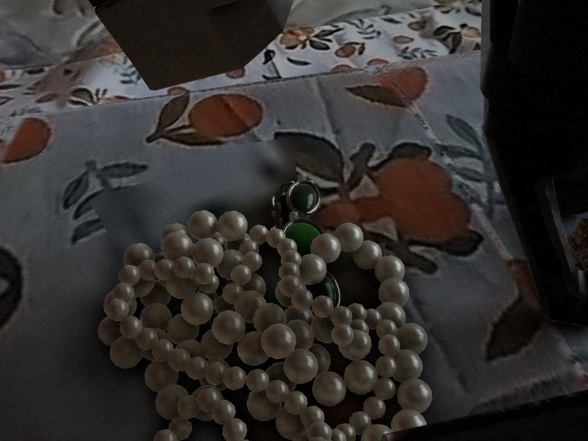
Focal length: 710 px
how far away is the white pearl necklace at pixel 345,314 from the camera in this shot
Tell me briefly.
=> Roughly 0.151 m.
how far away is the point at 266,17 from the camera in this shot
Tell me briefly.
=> Roughly 0.132 m.
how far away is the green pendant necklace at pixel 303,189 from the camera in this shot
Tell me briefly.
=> Roughly 0.188 m.
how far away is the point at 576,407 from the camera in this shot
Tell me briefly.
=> Roughly 0.088 m.
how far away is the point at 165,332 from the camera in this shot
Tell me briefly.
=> Roughly 0.160 m.
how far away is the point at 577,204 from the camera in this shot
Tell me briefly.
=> Roughly 0.185 m.
